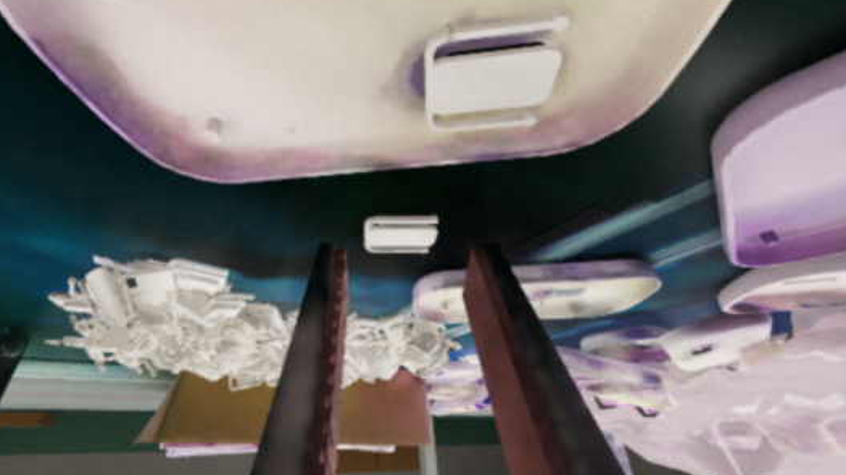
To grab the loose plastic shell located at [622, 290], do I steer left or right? From what I can see, right.
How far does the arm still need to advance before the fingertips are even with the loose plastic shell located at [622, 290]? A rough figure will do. 0.03 meters along the approach axis.
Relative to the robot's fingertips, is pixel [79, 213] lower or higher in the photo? Pixel [79, 213] is higher in the photo.
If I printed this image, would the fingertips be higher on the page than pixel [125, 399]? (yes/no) Yes.
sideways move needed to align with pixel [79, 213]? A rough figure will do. Should be 0.09 meters left.
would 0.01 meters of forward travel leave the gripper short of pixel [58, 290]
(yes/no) yes
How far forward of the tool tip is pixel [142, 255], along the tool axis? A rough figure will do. 0.02 meters or so.
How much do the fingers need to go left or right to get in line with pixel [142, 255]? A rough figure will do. 0.09 meters left.
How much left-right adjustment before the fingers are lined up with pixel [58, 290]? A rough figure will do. I'd say 0.14 meters left.
